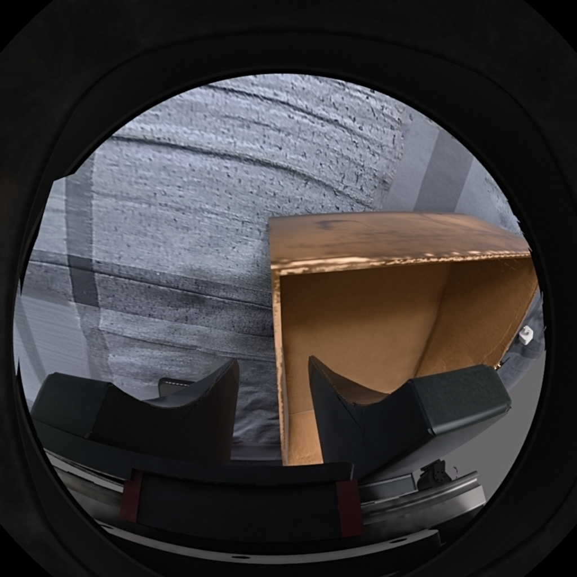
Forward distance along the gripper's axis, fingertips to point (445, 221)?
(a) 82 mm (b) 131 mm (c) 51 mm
a
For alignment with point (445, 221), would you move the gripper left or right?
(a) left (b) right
b
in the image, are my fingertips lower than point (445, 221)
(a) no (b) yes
b
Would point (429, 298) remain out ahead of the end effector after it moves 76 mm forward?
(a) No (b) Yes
b
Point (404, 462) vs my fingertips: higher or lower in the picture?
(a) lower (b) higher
a
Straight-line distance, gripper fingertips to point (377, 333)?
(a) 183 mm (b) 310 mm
a
